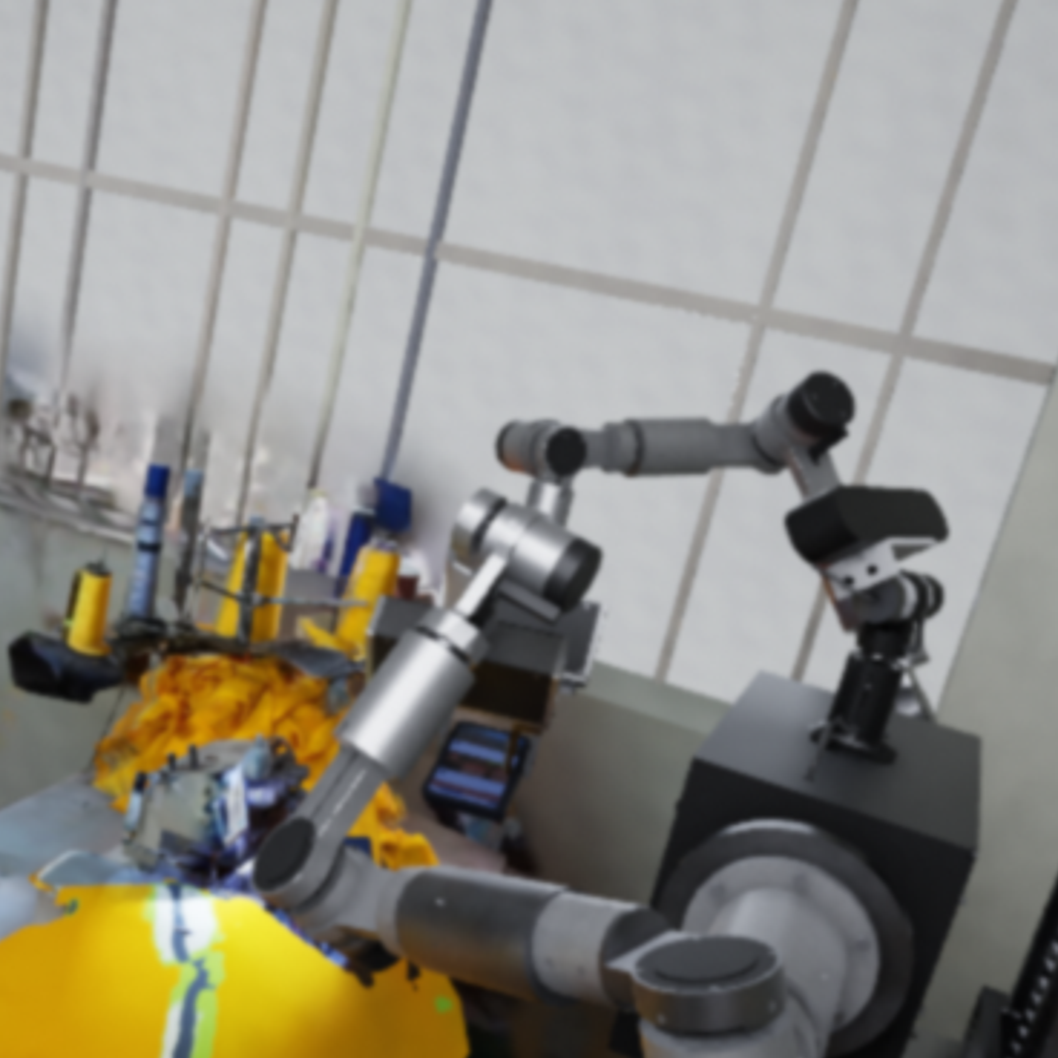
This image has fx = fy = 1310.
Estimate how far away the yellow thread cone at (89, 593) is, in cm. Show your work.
Real size ≈ 10.1 cm
Edges: (81, 643), (94, 564)
Size in the image = sqrt((94 - 81)^2 + (643 - 564)^2) = 80 px
Distance from the camera = focal length * real size / size in the image = 1310 * 10.1 / 80 = 165.4 cm
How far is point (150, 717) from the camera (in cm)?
181.5
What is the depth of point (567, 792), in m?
2.018
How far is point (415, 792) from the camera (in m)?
2.134
